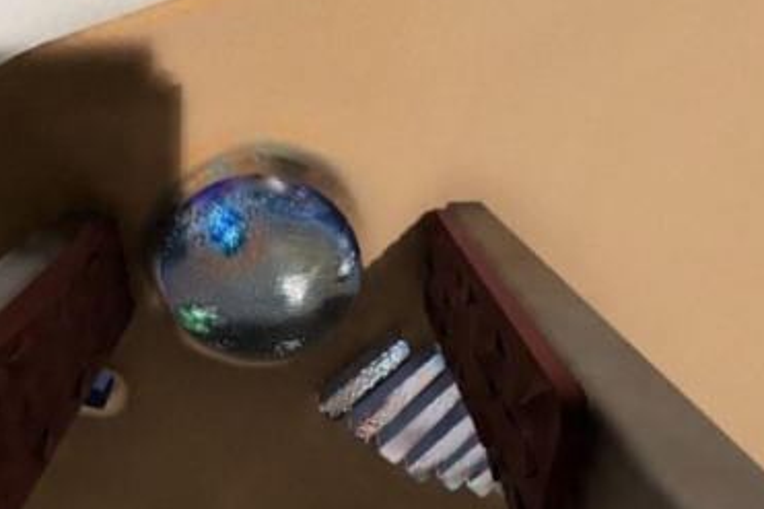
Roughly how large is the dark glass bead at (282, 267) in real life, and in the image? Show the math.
True size ≈ 2.7 cm
Endpoints: (159, 267), (361, 267)
Apparent size = 361 - 159 = 202 px
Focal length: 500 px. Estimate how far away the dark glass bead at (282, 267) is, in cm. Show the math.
Depth = focal length * true size / apparent size = 500 * 2.7 / 202 = 6.7 cm
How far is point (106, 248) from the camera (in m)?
0.065
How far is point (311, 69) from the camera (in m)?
0.065
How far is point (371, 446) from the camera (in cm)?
9.0
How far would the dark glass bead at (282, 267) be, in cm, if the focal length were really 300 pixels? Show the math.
Depth = focal length * true size / apparent size = 300 * 2.7 / 202 = 4.0 cm
